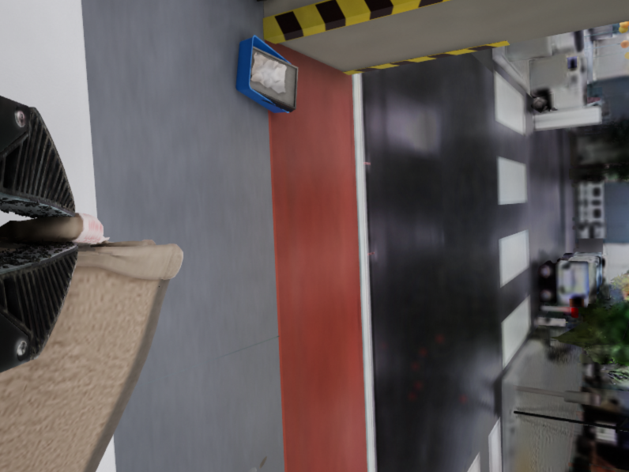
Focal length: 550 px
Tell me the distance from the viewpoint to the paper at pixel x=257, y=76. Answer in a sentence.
Seen from the camera, the paper at pixel x=257, y=76 lies at a depth of 6.8 ft.
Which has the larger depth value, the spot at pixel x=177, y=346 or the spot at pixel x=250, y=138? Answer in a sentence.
As for the spot at pixel x=177, y=346 and the spot at pixel x=250, y=138, the farther away is the spot at pixel x=250, y=138.
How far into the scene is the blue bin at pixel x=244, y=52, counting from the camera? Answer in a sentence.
The blue bin at pixel x=244, y=52 is at a depth of 6.7 ft.
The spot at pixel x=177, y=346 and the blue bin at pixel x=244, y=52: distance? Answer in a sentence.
The actual distance between the spot at pixel x=177, y=346 and the blue bin at pixel x=244, y=52 is close to 3.6 ft.
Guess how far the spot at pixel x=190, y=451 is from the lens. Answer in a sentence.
The camera depth at the spot at pixel x=190, y=451 is 5.9 ft.
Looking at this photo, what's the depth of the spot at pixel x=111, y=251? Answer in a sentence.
The distance from the camera to the spot at pixel x=111, y=251 comes out to 0.7 ft.
